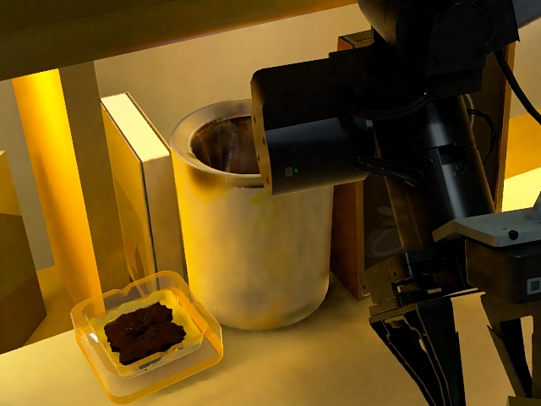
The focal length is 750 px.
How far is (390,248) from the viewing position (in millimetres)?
659

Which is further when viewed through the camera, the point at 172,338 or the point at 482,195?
the point at 172,338

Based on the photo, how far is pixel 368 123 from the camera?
0.43 metres

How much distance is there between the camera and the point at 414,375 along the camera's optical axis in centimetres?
42.9

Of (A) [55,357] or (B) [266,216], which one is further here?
(A) [55,357]

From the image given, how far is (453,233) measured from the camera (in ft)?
1.24

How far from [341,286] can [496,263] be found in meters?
0.35

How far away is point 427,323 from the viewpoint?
385 mm

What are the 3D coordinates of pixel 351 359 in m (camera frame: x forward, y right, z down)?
(0.607, 0.066, 0.127)

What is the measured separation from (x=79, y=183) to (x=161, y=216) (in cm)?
13.8

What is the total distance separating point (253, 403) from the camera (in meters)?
0.57

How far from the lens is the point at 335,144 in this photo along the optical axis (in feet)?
1.37

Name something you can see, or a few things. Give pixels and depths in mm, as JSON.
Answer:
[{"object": "translucent ashtray", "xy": [165, 330], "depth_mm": 600}]

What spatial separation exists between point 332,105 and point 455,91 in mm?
66

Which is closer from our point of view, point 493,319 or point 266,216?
point 493,319

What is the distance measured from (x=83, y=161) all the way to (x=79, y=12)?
0.12 metres

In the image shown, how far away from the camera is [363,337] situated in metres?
0.63

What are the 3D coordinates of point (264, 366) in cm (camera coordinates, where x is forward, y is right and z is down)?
(60.3, -0.5, 13.2)
